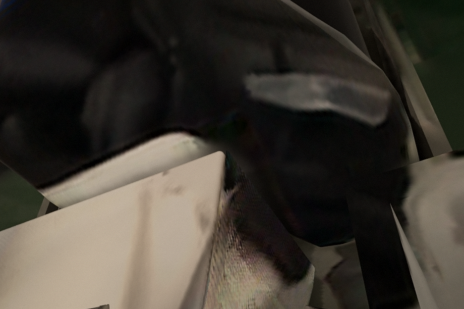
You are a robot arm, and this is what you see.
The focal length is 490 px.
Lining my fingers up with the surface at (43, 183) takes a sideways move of 186 millimeters left.
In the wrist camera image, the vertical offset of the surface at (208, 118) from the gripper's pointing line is 114 millimeters up.
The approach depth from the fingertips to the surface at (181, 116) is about 346 millimeters.
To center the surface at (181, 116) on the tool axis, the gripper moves 19 millimeters left and 119 millimeters up.
